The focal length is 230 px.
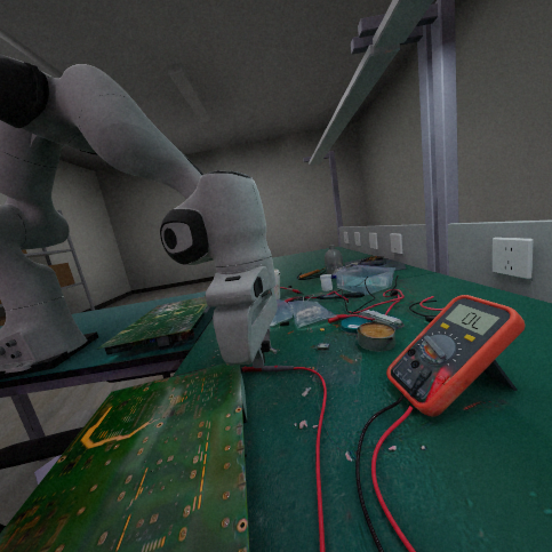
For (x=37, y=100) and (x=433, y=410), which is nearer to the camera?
(x=433, y=410)

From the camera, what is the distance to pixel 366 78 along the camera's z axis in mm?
784

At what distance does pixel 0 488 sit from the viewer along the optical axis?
111.8 centimetres

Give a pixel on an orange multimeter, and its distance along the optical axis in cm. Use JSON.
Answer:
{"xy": [460, 346], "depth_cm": 26.8}

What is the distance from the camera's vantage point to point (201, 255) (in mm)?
345

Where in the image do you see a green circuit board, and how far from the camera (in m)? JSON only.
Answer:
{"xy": [151, 329], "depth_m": 0.604}

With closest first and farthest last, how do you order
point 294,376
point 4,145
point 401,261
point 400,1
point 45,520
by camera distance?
point 45,520, point 294,376, point 4,145, point 400,1, point 401,261

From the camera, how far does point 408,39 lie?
67.7 centimetres

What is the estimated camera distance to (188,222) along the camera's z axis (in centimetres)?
32.5

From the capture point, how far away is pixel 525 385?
0.28 metres

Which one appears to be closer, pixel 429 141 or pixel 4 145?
pixel 4 145

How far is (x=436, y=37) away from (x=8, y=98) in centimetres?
96.5

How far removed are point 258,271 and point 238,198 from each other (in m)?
0.10

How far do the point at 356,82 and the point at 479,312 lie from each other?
880mm

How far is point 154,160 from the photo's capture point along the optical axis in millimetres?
421

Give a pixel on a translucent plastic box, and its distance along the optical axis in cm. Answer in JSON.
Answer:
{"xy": [375, 279], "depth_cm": 70.7}

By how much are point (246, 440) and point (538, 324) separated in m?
0.52

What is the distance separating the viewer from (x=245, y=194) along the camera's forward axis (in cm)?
31.2

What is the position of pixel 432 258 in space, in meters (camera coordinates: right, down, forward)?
(0.534, -0.059, 0.800)

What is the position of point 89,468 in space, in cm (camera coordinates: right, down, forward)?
(-18.4, 18.9, 22.9)

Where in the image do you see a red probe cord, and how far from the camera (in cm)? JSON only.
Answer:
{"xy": [399, 421], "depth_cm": 24.8}
